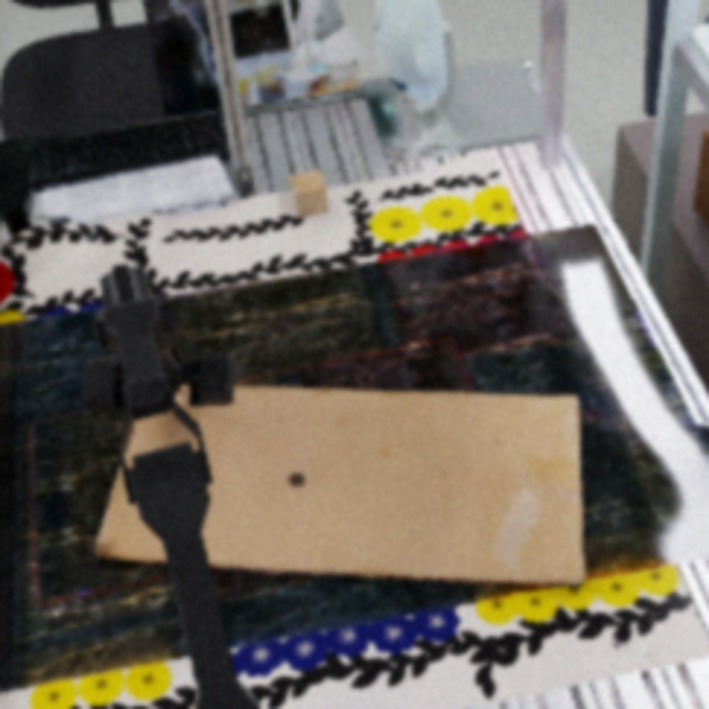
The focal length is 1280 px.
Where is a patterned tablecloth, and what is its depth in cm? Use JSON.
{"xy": [299, 666], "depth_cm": 141.3}
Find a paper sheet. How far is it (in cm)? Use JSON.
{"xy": [97, 194], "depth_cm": 207.2}
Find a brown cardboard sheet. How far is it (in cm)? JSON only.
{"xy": [284, 468], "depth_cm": 161.6}
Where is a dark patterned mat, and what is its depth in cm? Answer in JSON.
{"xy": [526, 339], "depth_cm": 176.5}
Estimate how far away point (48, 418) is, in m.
1.72
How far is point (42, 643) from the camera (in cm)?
145.7
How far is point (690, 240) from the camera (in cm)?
264.1
